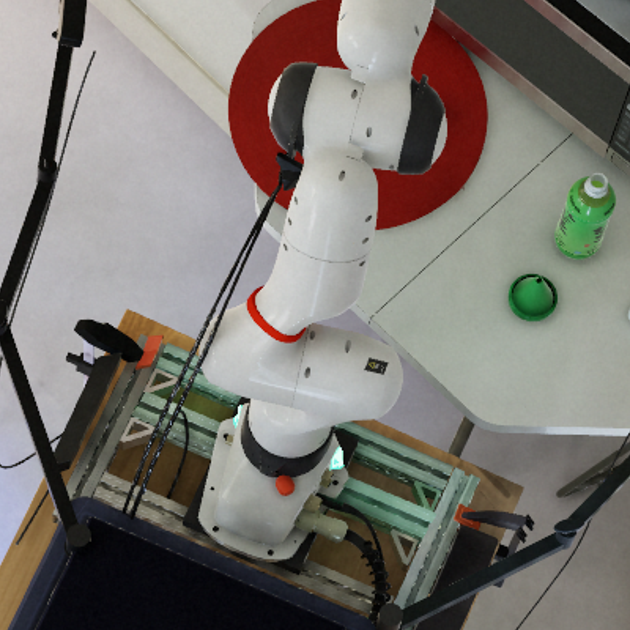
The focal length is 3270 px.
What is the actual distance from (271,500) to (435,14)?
824 millimetres

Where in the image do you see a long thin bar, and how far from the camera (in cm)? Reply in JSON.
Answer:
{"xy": [103, 367], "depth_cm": 442.9}

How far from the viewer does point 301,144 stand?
3.948 m

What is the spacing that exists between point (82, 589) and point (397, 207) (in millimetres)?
817

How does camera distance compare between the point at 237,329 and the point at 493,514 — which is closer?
the point at 237,329

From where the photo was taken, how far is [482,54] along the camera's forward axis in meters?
4.687

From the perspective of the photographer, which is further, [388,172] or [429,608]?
[388,172]

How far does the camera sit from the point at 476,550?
4371 mm

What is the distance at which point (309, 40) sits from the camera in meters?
4.722

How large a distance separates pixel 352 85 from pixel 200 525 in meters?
0.716

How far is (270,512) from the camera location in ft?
14.086

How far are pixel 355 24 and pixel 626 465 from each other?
0.738m

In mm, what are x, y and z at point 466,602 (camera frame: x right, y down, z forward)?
(202, 382, 4340)

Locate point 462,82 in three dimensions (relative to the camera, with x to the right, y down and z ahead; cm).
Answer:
(21.2, -33.5, 471.3)

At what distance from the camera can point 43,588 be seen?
4.163 metres

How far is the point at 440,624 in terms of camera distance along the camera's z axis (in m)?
4.326

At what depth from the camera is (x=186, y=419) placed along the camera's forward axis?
14.459 ft

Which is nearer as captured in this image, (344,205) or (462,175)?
(344,205)

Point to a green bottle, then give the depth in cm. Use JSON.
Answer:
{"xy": [581, 244], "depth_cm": 456.7}

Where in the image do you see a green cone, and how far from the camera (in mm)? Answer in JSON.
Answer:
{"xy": [534, 296], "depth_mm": 4550}
